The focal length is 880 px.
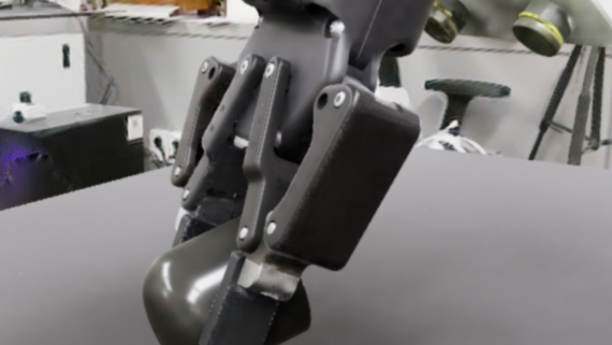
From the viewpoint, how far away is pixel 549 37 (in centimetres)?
33.4

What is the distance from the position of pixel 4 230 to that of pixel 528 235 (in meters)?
0.379

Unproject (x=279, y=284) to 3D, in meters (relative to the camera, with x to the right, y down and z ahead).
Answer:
(-0.009, 0.038, 0.300)

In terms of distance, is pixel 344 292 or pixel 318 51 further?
pixel 344 292

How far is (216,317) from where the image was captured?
0.306 m

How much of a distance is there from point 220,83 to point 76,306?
18.4cm

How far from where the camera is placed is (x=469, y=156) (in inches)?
36.78

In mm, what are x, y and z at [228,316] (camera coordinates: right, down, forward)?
(-27, 50, 307)

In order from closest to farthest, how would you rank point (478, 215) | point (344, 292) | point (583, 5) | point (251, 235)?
1. point (251, 235)
2. point (583, 5)
3. point (344, 292)
4. point (478, 215)

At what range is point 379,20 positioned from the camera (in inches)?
11.95

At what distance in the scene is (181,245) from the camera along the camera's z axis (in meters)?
0.332

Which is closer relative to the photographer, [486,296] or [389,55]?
[389,55]

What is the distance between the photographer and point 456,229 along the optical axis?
661 millimetres

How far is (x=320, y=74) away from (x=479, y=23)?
0.400 ft

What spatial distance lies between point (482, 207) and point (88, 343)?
0.387 meters

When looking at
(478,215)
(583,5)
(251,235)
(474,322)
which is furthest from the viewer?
(478,215)

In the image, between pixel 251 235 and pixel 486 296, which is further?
pixel 486 296

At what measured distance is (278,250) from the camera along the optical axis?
0.283 m

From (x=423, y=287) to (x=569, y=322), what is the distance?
8.6 centimetres

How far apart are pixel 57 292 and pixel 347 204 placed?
0.279 metres

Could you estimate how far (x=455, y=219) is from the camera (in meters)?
0.687

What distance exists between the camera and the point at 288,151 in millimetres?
313

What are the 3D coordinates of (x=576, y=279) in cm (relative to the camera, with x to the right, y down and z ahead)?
(16.5, 6.6, 55.7)
